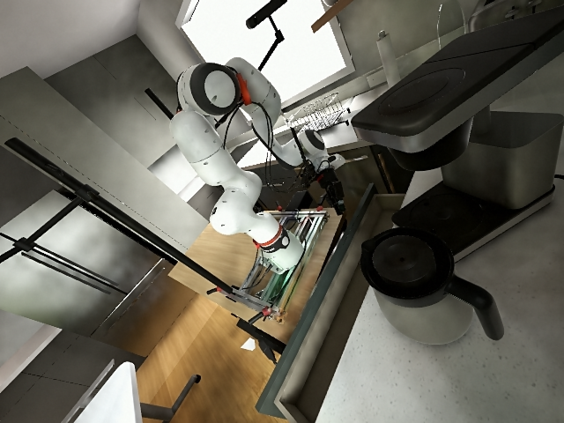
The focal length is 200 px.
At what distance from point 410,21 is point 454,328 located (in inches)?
58.27

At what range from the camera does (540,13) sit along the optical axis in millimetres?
275

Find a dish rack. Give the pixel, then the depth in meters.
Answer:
(327,123), 1.352 meters

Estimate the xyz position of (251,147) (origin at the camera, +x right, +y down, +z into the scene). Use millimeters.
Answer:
(-340, -714, 2260)

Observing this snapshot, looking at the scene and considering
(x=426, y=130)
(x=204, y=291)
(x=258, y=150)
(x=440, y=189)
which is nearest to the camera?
(x=426, y=130)

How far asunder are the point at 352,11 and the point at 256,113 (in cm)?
116.5

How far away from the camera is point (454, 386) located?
323 mm

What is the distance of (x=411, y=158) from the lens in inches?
13.71

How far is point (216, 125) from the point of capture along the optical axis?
101.5cm

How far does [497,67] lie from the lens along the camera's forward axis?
0.25 m

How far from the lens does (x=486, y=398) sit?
0.30 meters

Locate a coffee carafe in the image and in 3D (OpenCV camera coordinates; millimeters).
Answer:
[430,308], at (221, 145, 302)

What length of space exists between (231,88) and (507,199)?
0.61 metres

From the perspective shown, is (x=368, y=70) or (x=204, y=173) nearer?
(x=204, y=173)

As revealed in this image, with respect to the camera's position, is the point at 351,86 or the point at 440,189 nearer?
the point at 440,189

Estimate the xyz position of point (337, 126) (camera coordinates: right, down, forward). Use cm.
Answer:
(35.6, -54.9, 130.7)

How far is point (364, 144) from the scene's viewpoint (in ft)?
3.34

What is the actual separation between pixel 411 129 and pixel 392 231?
0.18m

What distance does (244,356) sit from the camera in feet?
5.30
